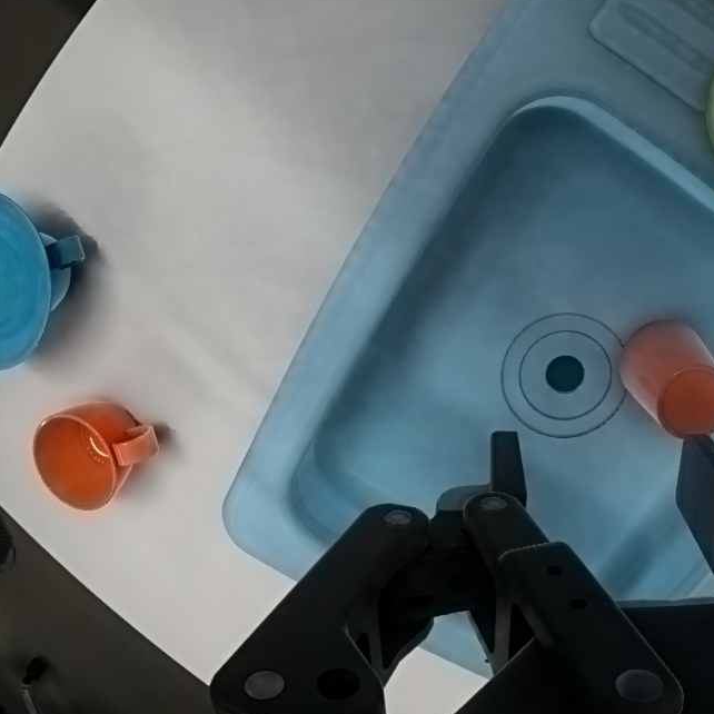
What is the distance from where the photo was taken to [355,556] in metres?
0.11

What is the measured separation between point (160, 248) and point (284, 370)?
0.315 ft

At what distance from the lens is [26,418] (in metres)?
0.39

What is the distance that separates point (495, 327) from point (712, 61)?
144 millimetres

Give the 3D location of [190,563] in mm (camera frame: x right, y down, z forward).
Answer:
(-110, 130, 394)

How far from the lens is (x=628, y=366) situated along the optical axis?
256 mm

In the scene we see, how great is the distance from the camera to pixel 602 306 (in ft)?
0.87

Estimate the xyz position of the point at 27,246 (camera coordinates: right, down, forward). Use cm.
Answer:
(-17.4, -6.0, 30.7)

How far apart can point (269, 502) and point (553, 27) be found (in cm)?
20.5

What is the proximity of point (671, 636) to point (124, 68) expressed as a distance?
1.168 ft

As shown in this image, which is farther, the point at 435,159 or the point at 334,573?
the point at 435,159

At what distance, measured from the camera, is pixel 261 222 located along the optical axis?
12.82 inches

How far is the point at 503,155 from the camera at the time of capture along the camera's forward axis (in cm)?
25.4

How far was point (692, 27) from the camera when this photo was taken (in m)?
0.17

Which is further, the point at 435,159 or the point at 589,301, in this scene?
the point at 589,301

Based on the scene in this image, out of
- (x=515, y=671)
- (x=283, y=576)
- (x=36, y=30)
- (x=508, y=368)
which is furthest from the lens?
(x=36, y=30)

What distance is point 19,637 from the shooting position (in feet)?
4.60
